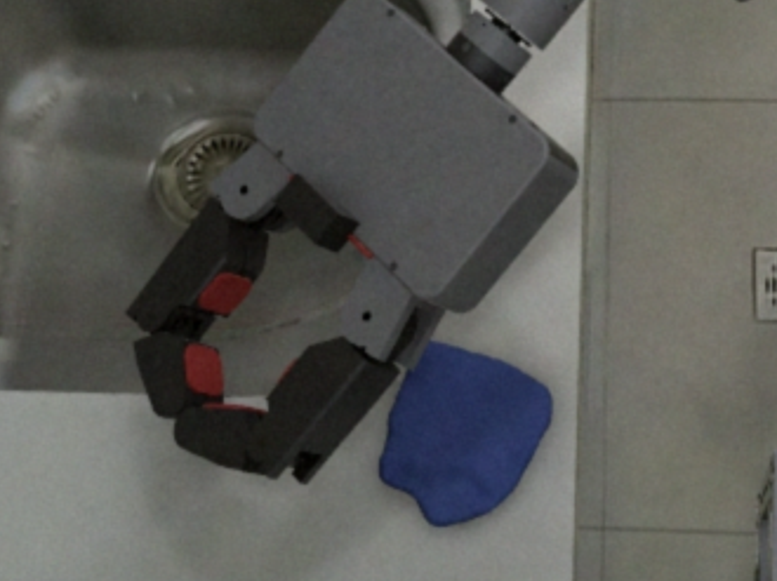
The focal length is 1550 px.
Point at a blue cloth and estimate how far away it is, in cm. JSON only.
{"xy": [488, 403], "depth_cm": 101.2}
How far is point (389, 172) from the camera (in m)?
0.880
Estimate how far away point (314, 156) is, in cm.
90.4
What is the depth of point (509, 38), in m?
0.874
